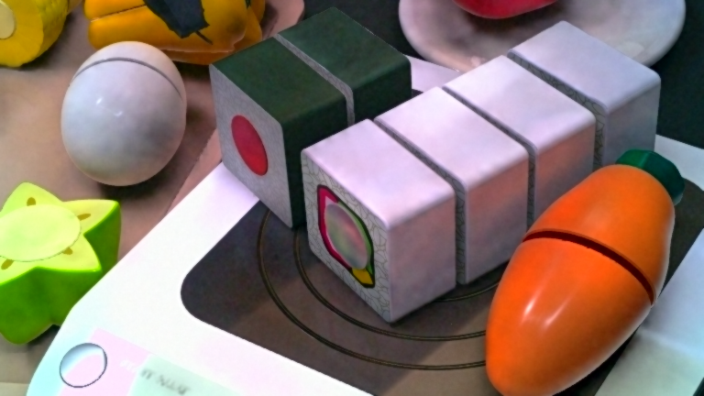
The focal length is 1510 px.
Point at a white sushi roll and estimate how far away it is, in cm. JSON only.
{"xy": [373, 196], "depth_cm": 37.1}
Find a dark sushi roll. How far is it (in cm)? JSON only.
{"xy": [274, 91], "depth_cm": 40.5}
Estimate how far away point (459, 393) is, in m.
0.370
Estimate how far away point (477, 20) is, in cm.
54.4
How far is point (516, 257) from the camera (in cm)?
36.7
